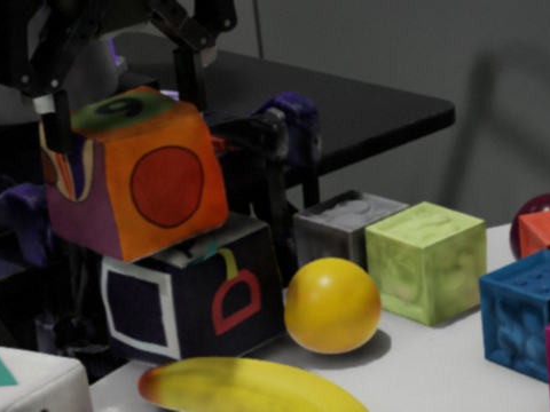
Which has the larger depth value, the surface at x=186, y=42 or the surface at x=529, y=94?
Answer: The surface at x=529, y=94.
Estimate the real-world distance between the surface at x=133, y=354 and the multicolored cube at x=126, y=193.
Answer: Roughly 12 centimeters.
What's the z-distance of the multicolored cube at x=126, y=193 from the camera?
Answer: Roughly 98 centimeters.
What's nearer the camera in this picture, the lime green block at x=438, y=266 or the surface at x=477, y=20?
Answer: The lime green block at x=438, y=266.
Estimate depth: the surface at x=324, y=50.
Answer: Roughly 260 centimeters.
Distance of the surface at x=380, y=41 from the lens?
Answer: Roughly 250 centimeters.
Could you estimate how far the surface at x=133, y=354 is from the camera?
Answer: Roughly 105 centimeters.
